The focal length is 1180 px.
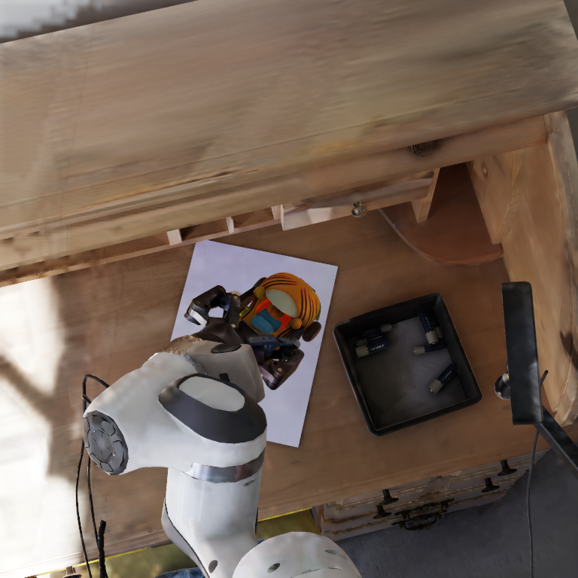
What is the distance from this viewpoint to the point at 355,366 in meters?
1.712

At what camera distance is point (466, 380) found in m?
1.681

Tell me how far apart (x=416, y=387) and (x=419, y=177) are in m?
0.326

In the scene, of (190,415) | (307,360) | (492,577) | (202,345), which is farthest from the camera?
(492,577)

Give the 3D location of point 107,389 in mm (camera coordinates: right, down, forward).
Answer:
(-183, 101, 1193)

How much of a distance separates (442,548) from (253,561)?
57.99 inches

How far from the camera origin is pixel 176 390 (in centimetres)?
116.8

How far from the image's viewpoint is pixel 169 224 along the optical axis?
1.401 m

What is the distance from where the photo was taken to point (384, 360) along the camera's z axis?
5.625 feet

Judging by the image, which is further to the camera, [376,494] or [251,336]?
[376,494]

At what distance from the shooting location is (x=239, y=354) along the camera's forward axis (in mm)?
1237

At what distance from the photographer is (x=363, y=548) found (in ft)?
7.847

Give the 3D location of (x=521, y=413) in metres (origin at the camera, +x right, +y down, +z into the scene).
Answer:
(0.265, 0.142, 1.343)

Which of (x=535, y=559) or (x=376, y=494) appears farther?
(x=535, y=559)

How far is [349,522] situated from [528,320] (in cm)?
77.1

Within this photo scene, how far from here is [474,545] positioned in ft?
7.843

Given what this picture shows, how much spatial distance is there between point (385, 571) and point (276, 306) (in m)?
1.126
